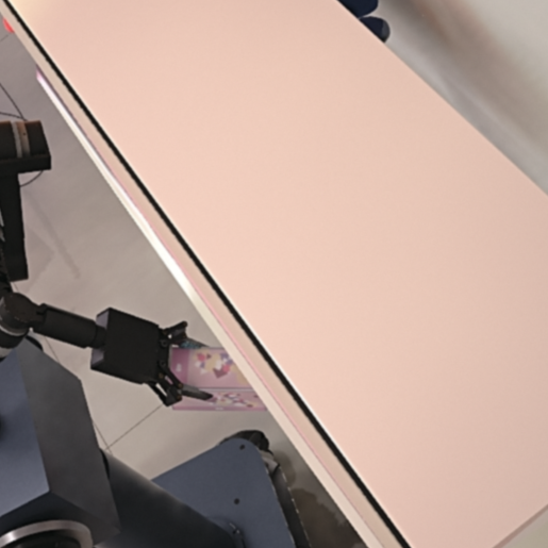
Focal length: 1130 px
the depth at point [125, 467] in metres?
2.03 metres
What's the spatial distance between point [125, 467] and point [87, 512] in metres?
0.29 metres
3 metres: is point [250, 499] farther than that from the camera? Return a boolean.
false
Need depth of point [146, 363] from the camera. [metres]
1.75 metres
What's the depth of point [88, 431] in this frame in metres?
1.92 metres
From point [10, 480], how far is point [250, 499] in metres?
0.87 metres
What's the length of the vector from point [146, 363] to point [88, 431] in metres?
0.24 metres
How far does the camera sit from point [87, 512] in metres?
1.75 metres
